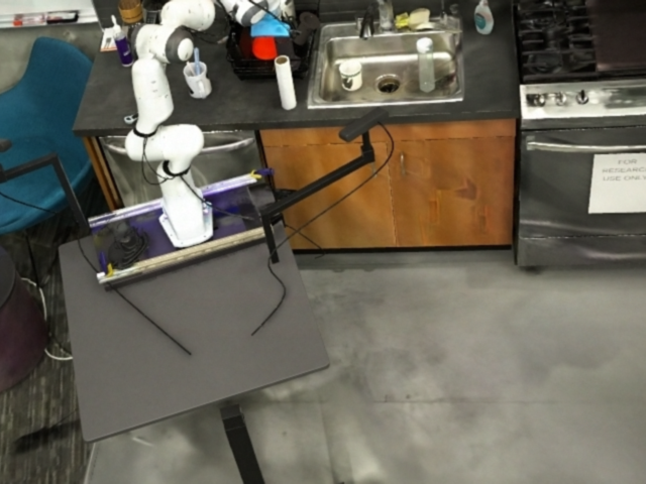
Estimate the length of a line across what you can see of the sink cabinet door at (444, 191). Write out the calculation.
True size ≈ 45.3 cm
Edge pixels: (391, 193), (513, 190)
Size in the image = √((513 − 391)² + (193 − 190)²) = 122 px
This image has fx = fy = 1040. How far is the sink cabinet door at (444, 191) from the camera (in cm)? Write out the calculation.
Distance = focal length × true size ÷ size in the image = 1040 × 45.3 ÷ 122 = 386.2 cm
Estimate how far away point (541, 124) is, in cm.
349.2
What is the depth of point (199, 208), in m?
3.502
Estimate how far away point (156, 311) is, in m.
3.412
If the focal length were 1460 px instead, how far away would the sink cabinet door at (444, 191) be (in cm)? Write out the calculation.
Distance = focal length × true size ÷ size in the image = 1460 × 45.3 ÷ 122 = 542.1 cm
